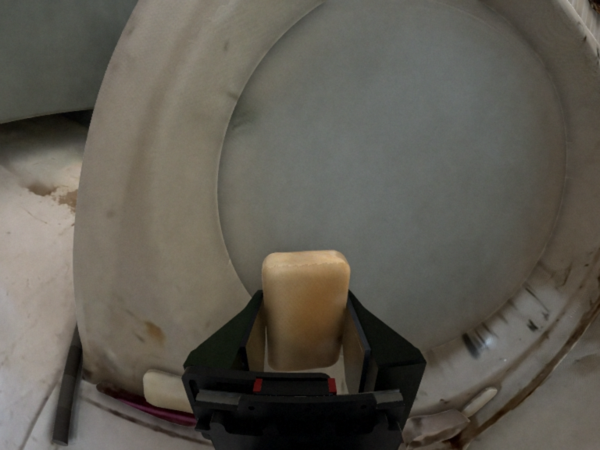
Query: Tell me the distance between the dark pink toothbrush at (133,401) and the soap bar at (318,279). Report lengths in cm.
Result: 22.4
Query: When you look at this picture and think about how far things are from the camera, which would you say is nearer, the translucent soap dish at (443,425) or the dark pink toothbrush at (133,401)?
Result: dark pink toothbrush
Query: As seen in the photo, which lies farther from the camera: pixel (102,23) or pixel (183,217)?
Result: pixel (102,23)
Query: Judging from the image, how far is the translucent soap dish at (443,425) from the black hose at (64,425) (cm)?
Result: 40.2
Query: How far off is the black hose at (64,425) from whoever took this picture (cm)?
Result: 12.3
Query: How far is it from pixel (409,370) over to pixel (183,217) (cm)?
Result: 16.5
